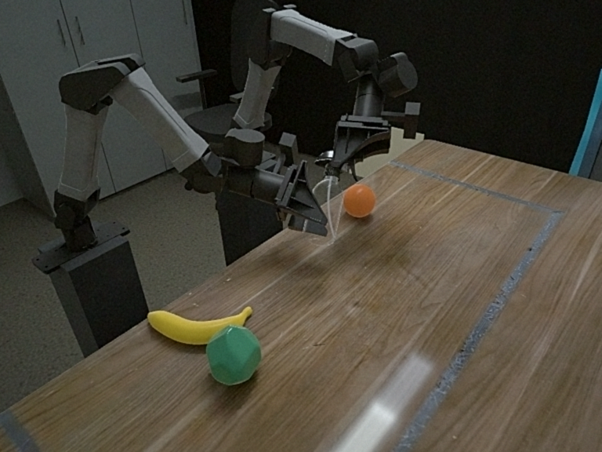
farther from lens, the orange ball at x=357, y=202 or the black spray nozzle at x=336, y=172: the orange ball
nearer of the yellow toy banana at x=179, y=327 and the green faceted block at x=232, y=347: the green faceted block
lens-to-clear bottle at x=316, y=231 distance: 80.1 centimetres
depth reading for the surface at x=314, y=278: 88.1 centimetres
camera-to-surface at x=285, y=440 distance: 60.3 centimetres
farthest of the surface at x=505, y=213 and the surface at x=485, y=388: the surface at x=505, y=213
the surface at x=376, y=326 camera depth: 76.8 centimetres
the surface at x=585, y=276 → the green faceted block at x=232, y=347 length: 67.3 centimetres
